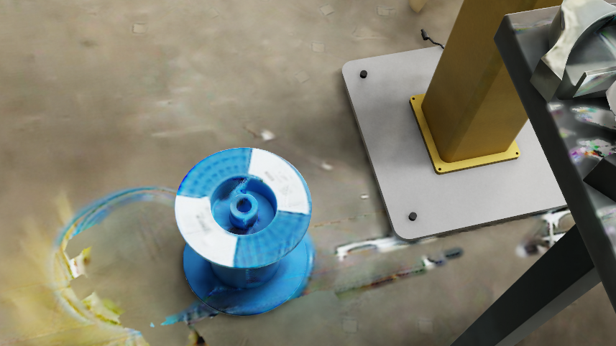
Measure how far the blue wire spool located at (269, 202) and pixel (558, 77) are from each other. The distance is about 0.80 meters.
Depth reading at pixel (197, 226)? It's roughly 1.21 meters from the lens.
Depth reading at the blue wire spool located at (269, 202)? Approximately 1.29 meters.
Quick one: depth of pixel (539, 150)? The depth is 1.60 meters.
